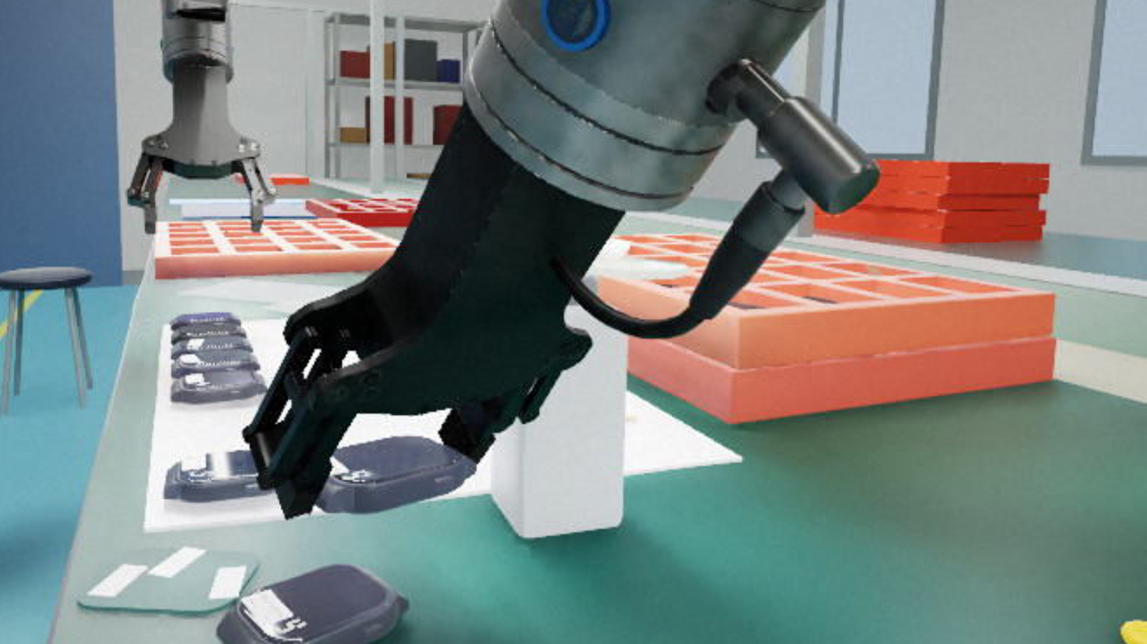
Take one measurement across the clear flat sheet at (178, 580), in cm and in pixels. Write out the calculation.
True size ≈ 5.7 cm
Endpoints: (91, 580), (249, 580)
Size in the image = 249 - 91 = 158 px
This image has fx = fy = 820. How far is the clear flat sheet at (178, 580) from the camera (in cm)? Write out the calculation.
Depth = focal length · true size / size in the image = 820 · 5.7 / 158 = 29.6 cm
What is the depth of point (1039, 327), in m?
0.60
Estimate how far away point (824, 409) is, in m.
0.52
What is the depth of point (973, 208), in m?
1.62
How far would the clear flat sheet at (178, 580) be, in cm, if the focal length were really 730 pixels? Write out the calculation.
Depth = focal length · true size / size in the image = 730 · 5.7 / 158 = 26.3 cm
